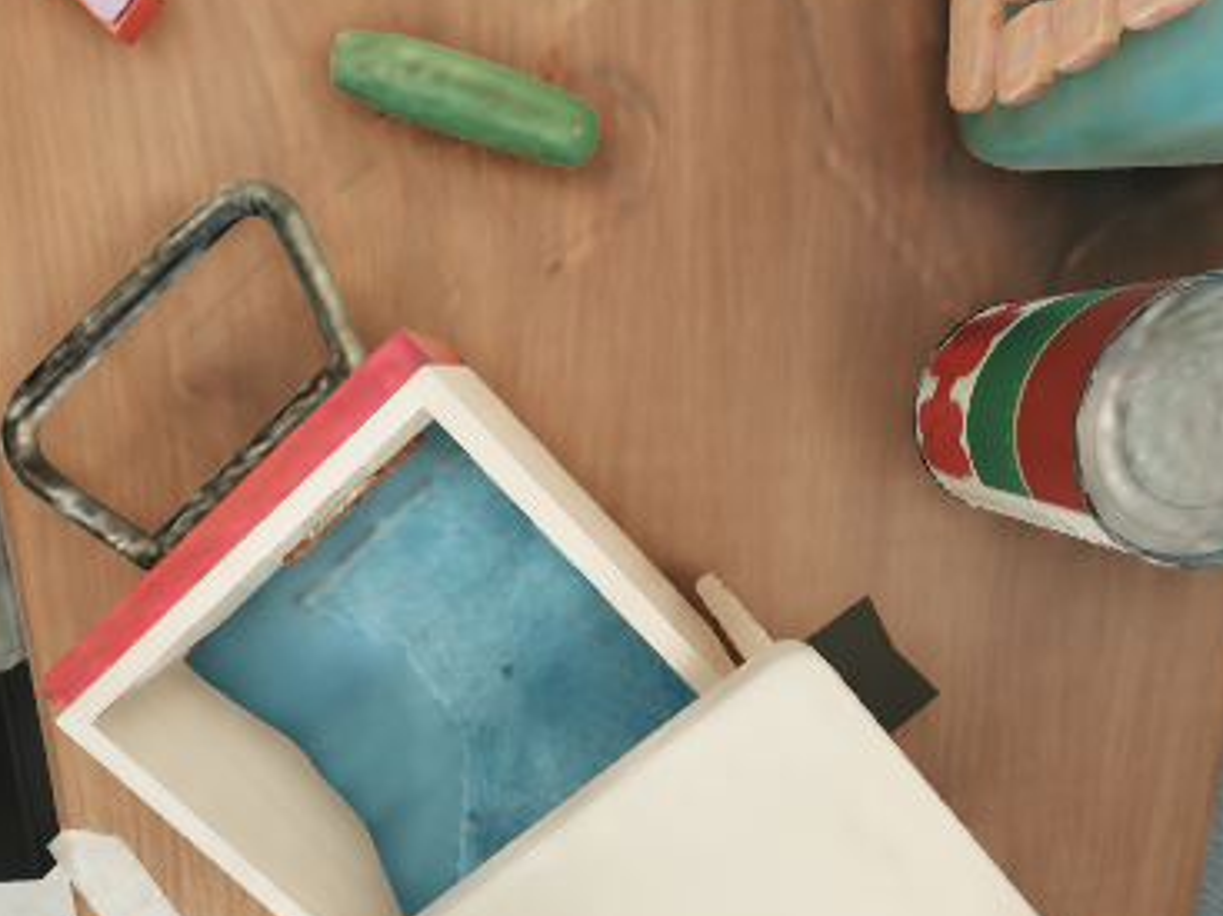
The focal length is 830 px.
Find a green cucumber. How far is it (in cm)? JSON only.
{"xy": [481, 104], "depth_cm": 21.6}
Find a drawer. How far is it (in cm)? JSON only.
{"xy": [274, 507], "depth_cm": 17.4}
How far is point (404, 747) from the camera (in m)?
0.23
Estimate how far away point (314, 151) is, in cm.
23.6
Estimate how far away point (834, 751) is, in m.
0.17
